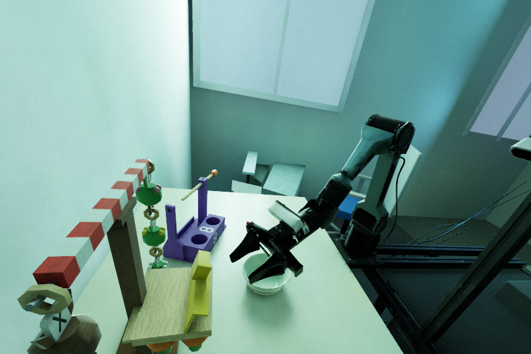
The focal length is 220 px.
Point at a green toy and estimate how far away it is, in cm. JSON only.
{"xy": [151, 237], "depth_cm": 39.8}
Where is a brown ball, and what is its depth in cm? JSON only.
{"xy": [74, 344], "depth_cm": 15.8}
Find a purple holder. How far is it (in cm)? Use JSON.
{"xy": [195, 232], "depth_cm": 64.6}
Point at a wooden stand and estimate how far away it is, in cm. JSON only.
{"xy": [190, 292], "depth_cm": 33.5}
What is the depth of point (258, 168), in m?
2.078
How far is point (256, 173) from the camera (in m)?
1.964
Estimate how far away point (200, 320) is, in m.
0.314
